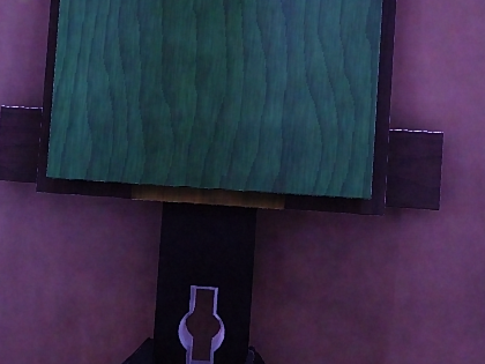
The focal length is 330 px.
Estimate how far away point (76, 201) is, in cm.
13.0
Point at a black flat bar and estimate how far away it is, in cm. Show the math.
Pixel: (222, 259)
Edges: (156, 302), (250, 308)
Size in the image = √((250 − 156)² + (308 − 302)²) = 94 px
Actual size ≈ 2.6 cm
Distance = focal length × actual size / size in the image = 330 × 2.6 / 94 = 9.1 cm
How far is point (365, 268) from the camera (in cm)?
12.6
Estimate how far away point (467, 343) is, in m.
0.124
